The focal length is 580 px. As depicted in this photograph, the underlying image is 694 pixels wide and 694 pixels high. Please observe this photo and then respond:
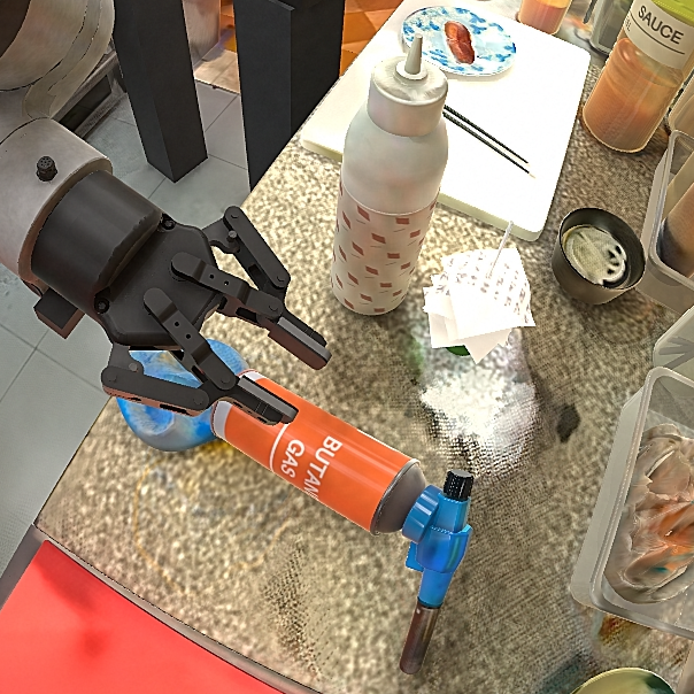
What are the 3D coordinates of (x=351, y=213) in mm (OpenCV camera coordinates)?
(3, -101, 429)

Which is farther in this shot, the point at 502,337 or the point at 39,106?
the point at 502,337

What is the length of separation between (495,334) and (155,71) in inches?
47.92

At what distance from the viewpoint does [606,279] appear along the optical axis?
0.558m

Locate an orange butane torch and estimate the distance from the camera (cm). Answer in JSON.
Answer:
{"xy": [364, 488], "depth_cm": 39.7}

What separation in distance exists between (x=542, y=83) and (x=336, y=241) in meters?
0.443

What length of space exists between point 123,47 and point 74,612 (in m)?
1.319

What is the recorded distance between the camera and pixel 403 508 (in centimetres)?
39.5

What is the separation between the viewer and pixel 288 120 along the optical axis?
40.42 inches

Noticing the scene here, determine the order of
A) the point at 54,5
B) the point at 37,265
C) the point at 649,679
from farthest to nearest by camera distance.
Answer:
the point at 649,679 > the point at 37,265 > the point at 54,5

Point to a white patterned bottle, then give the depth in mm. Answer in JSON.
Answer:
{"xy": [388, 237], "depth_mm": 435}

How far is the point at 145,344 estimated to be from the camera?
30.0 cm

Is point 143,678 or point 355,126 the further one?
point 143,678

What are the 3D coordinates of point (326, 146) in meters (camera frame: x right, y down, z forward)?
(-0.022, -0.226, 0.623)

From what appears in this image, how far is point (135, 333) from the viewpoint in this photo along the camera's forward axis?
0.969ft

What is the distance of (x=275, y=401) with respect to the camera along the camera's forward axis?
315mm

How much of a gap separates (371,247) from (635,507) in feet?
1.076

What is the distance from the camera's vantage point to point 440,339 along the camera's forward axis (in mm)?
509

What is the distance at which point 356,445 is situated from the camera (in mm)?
417
